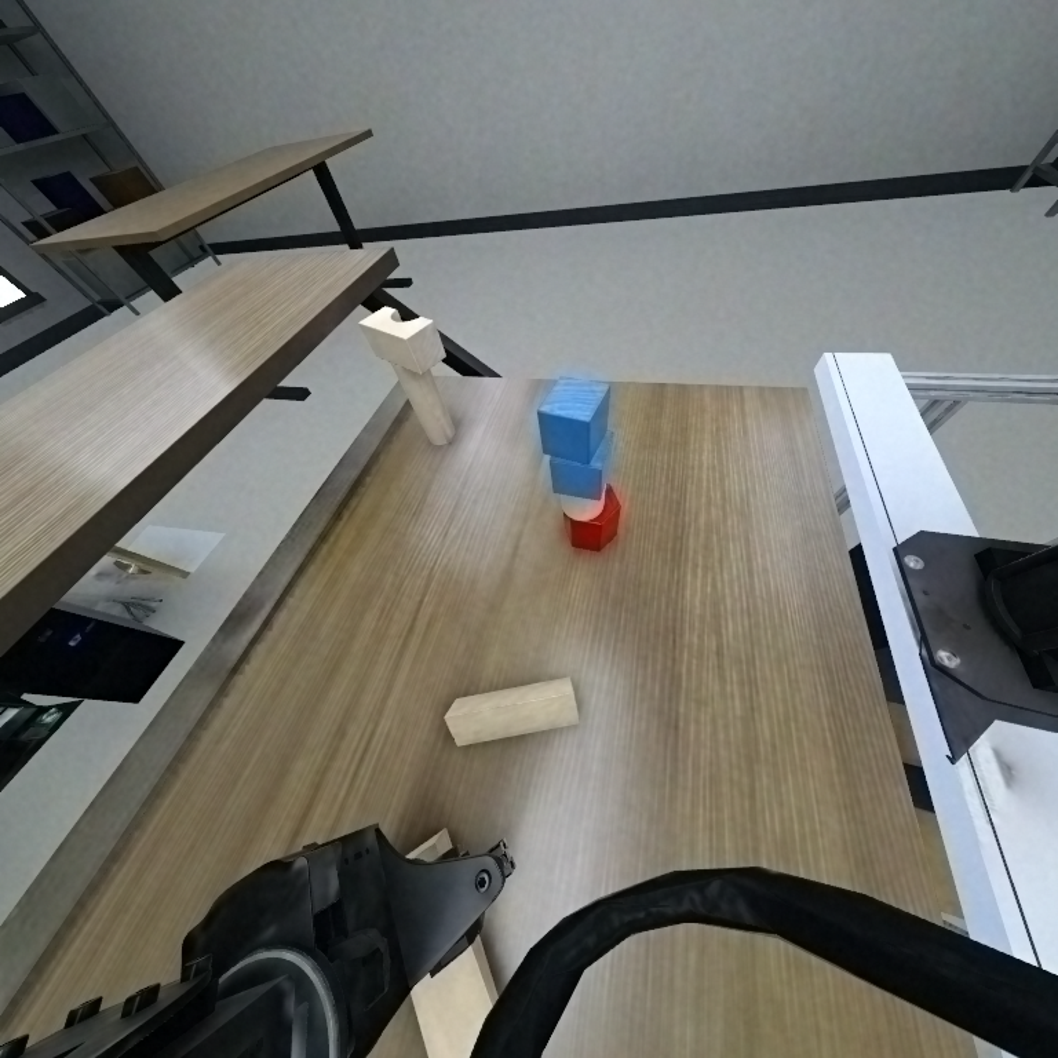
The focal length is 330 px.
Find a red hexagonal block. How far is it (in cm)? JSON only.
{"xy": [595, 537], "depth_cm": 24.2}
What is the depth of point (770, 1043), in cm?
13.2
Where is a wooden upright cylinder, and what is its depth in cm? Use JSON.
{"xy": [433, 411], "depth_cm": 31.8}
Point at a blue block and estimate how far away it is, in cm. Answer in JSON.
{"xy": [568, 416], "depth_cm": 15.6}
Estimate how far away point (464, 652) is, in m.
0.232
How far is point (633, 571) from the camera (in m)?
0.248
